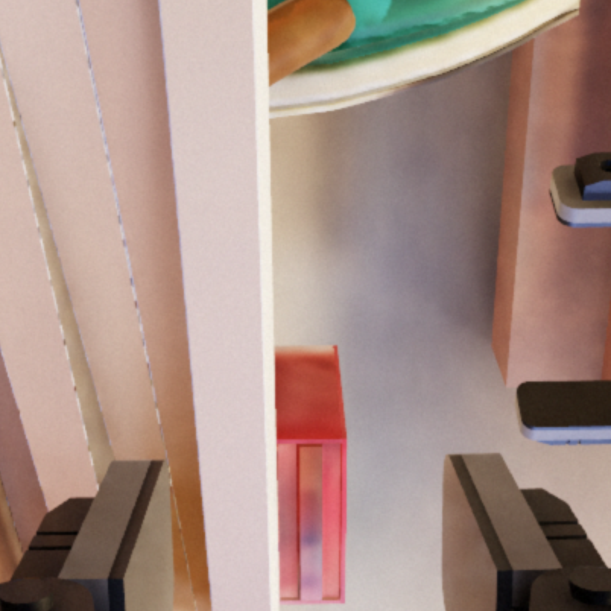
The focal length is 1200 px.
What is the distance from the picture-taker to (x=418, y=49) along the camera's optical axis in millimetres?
639

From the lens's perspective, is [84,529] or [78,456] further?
[78,456]

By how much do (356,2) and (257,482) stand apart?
0.411 metres

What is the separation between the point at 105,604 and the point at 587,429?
31.0 centimetres

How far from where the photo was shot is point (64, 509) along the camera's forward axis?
14.6 centimetres

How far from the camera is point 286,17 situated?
23.77 inches

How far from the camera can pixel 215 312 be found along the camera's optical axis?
0.238m

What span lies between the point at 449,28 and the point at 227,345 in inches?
17.33

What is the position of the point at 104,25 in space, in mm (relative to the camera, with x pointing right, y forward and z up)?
(-35, 214, 49)

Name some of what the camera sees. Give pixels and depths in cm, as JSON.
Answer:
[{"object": "wooden tool handle", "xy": [301, 23], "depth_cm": 60.3}]

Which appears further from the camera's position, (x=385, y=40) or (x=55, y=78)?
(x=385, y=40)

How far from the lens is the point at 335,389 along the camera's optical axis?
0.832 metres

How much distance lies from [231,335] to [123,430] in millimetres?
104

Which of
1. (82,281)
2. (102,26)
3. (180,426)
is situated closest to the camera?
(102,26)

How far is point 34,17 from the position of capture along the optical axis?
0.212m

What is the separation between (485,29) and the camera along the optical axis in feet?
2.116

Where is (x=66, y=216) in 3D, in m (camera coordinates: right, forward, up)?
(-0.051, 0.257, 0.019)

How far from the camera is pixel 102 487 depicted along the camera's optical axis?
0.467ft
